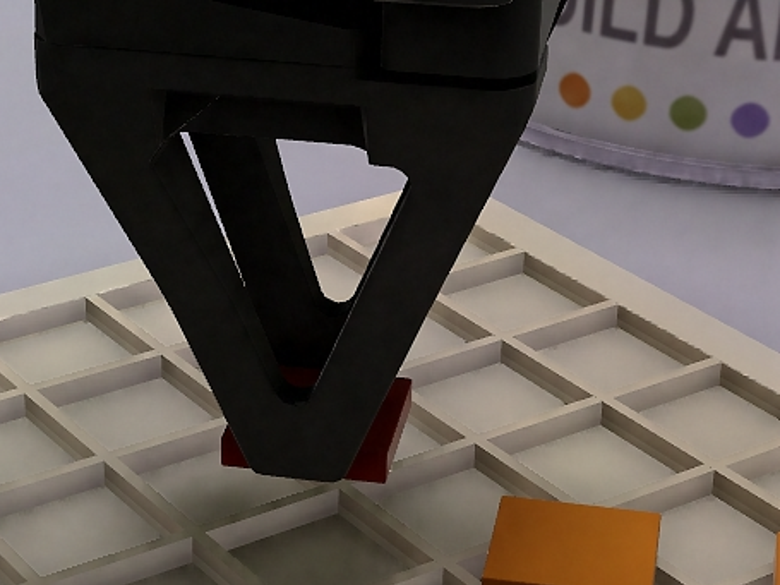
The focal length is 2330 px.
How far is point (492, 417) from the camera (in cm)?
42.4
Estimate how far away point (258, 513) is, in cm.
38.5
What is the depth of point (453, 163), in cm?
30.8
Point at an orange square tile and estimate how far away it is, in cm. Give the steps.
Position in the image: (594, 541)
Endpoints: (488, 550), (654, 569)
Size in the image = sqrt((654 - 488)^2 + (569 - 550)^2) = 167 px
True size: about 2.6 cm
Depth = focal length * true size / size in the image = 2330 * 2.6 / 167 = 36.3 cm
